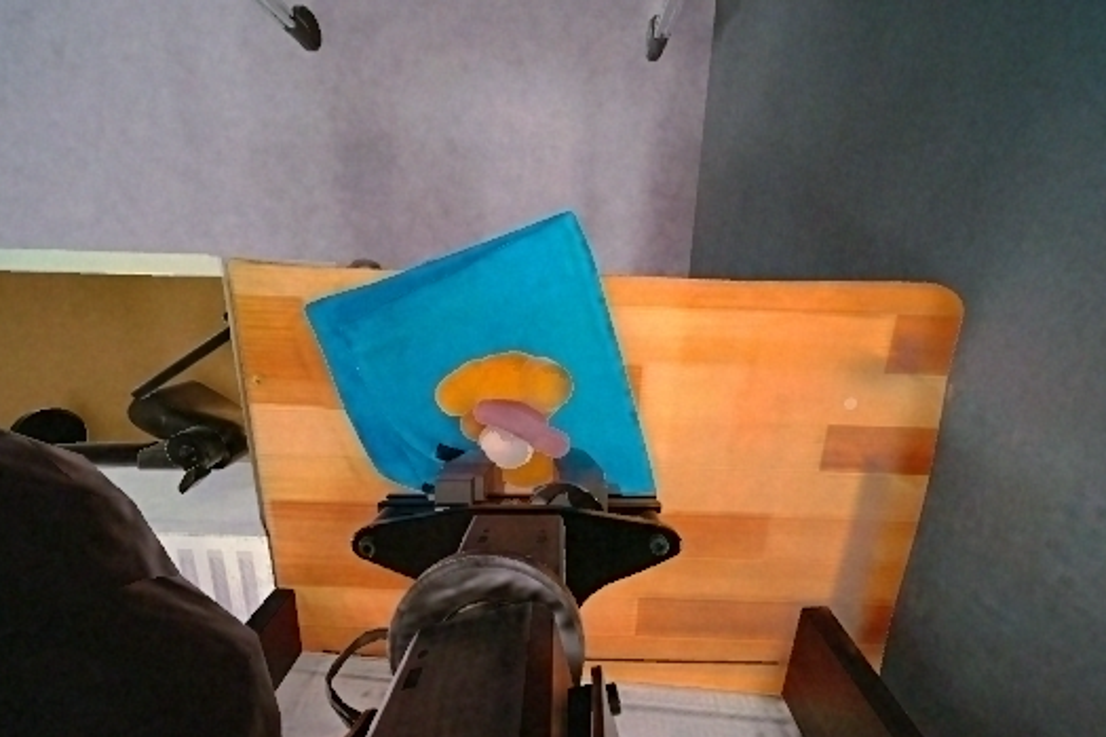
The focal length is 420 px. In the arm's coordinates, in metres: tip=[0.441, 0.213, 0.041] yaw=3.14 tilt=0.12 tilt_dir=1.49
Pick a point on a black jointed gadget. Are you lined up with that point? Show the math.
Black jointed gadget: pixel (197, 436)
Going straight down, the gripper lands at: (534, 444)
Offset right in the image ≈ -0.234 m
Offset up in the image ≈ -0.017 m
Image right, in the arm's axes = (cos(yaw), sin(yaw)) = (cos(3.14), sin(3.14)) = (-1.000, 0.002)
Image up, in the arm's axes = (-sin(yaw), cos(yaw)) = (-0.002, -1.000)
Move = offset right × image right + offset up × image up = -0.234 × (-1.000, 0.002) + (-0.017) × (-0.002, -1.000) = (0.234, 0.017) m
Goal = tip + move = (0.441, 0.213) + (0.234, 0.017) = (0.675, 0.230) m
Distance to move = √(0.234² + 0.017²) = 0.235 m
Lined up (within 0.02 m)? 0.235 ≥ 0.02, so no
